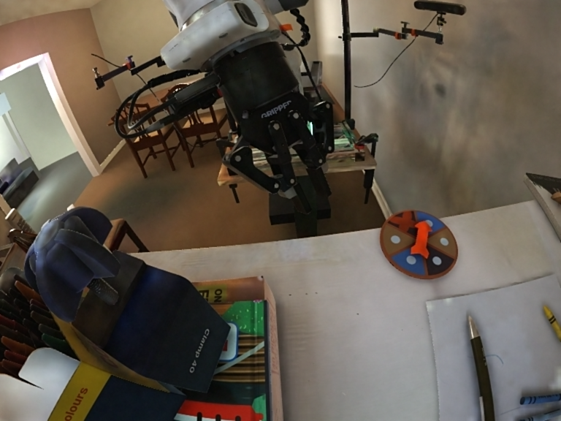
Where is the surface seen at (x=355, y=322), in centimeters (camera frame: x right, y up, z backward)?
(6.7, -10.0, -19.2)

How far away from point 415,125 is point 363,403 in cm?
131.1

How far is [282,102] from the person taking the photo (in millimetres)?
221

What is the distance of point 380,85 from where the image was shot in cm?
141.2

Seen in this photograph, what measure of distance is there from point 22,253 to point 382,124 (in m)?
1.85

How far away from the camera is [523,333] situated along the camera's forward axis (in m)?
0.13

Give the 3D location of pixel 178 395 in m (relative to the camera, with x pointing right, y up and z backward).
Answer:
(-0.059, -0.107, -0.103)

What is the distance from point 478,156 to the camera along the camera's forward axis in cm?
66.0

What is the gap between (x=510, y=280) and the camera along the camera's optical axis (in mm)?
177

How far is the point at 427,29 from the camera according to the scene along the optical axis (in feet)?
2.36

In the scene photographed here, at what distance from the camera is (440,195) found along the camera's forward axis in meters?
0.98

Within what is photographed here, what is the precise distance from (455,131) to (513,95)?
35.6 cm

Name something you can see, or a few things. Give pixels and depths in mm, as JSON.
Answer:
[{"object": "round colourful disc", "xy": [433, 245], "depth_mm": 231}, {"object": "pen", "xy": [487, 389], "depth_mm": 106}]

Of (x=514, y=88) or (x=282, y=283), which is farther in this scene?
(x=514, y=88)

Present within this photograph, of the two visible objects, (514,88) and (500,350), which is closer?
(500,350)

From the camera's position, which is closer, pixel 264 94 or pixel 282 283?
pixel 264 94

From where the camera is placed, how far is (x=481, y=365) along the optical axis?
124 millimetres

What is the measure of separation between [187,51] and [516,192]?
87.6cm
